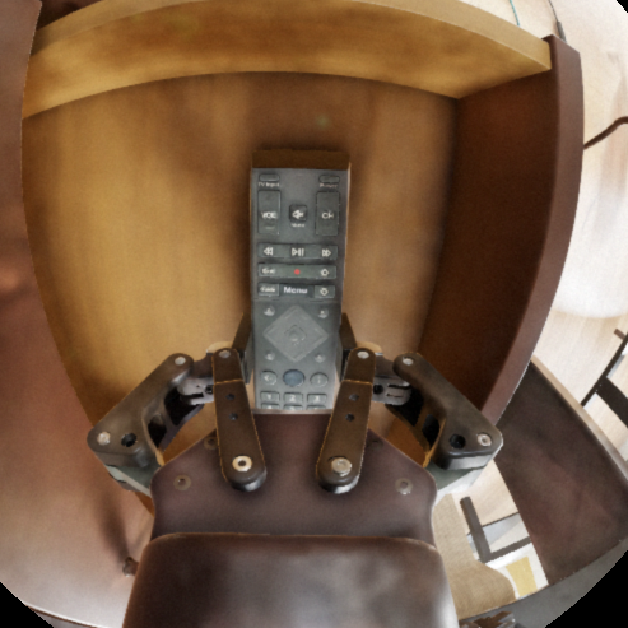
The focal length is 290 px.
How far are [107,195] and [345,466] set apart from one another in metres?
0.181

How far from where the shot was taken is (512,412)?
0.252 metres

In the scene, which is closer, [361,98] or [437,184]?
[361,98]

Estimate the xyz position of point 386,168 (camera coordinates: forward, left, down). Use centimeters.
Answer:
(13.7, -3.9, -7.5)

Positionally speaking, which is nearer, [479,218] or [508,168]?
[508,168]

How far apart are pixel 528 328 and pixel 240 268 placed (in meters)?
0.146

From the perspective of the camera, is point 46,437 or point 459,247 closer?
point 46,437

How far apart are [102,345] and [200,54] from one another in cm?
20.4

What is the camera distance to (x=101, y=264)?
0.153 meters

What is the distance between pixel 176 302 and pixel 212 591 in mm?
164

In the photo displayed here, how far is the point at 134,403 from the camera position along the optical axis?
3.47 inches

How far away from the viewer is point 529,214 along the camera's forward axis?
0.279 feet

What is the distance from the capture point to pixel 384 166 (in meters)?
0.137

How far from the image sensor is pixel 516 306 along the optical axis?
0.316 feet

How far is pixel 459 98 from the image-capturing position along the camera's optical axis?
0.116 m

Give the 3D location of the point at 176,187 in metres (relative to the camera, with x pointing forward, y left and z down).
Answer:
(0.135, 0.075, -0.067)

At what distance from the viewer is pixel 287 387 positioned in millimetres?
159
